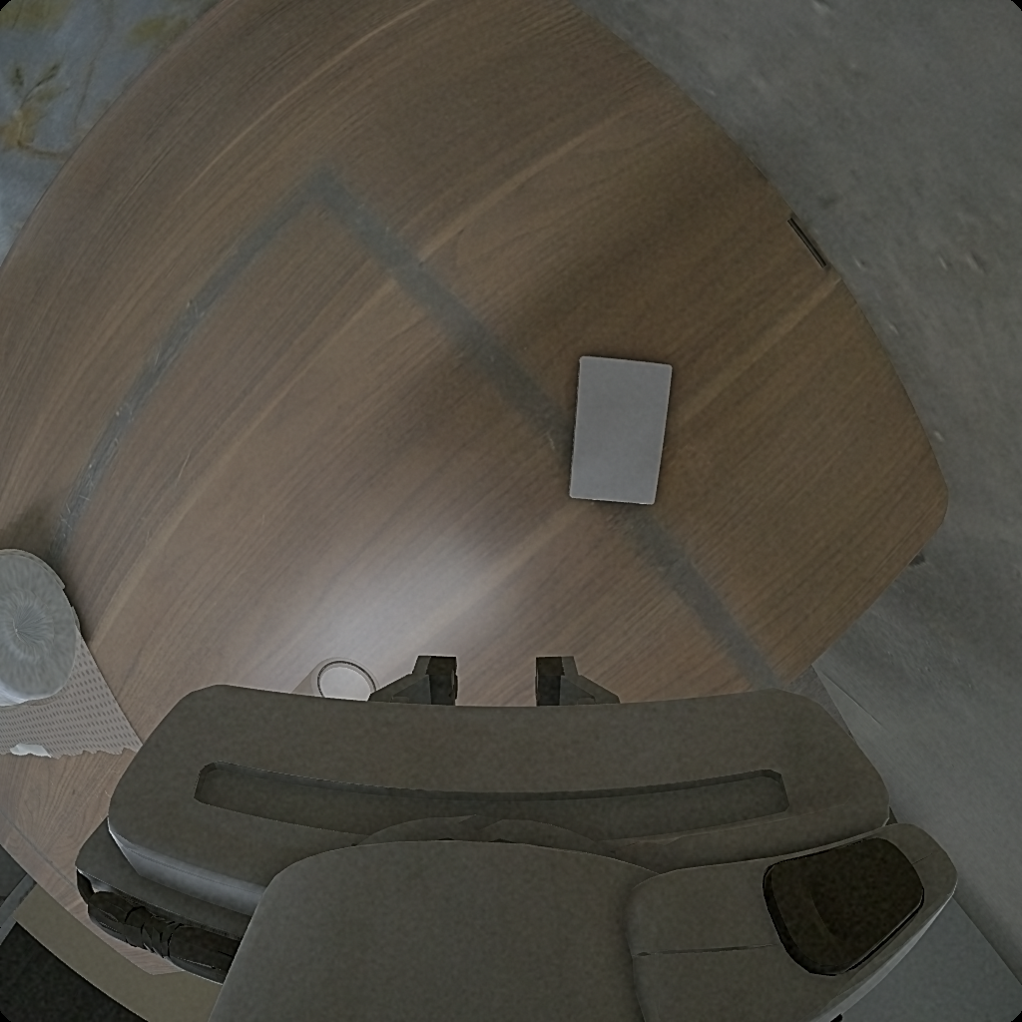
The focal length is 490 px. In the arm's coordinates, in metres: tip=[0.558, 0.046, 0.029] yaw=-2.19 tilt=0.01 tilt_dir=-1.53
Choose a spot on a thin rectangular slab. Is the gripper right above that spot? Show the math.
Thin rectangular slab: pixel (631, 413)
Going straight down, the gripper lands at: (500, 576)
Offset right in the image ≈ 0.075 m
Offset up in the image ≈ 0.098 m
Image right, in the arm's axes = (cos(yaw), sin(yaw)) = (cos(-2.19), sin(-2.19)) = (-0.580, -0.814)
Image up, in the arm's axes = (-sin(yaw), cos(yaw)) = (0.814, -0.580)
Move = offset right × image right + offset up × image up = 0.075 × (-0.580, -0.814) + 0.098 × (0.814, -0.580) = (0.036, -0.118) m
Target = tip + move = (0.558, 0.046) + (0.036, -0.118) = (0.594, -0.072) m
Length of the move = √(0.036² + (-0.118)²) = 0.123 m
Lined up (within 0.02 m)? 0.123 ≥ 0.02, so no
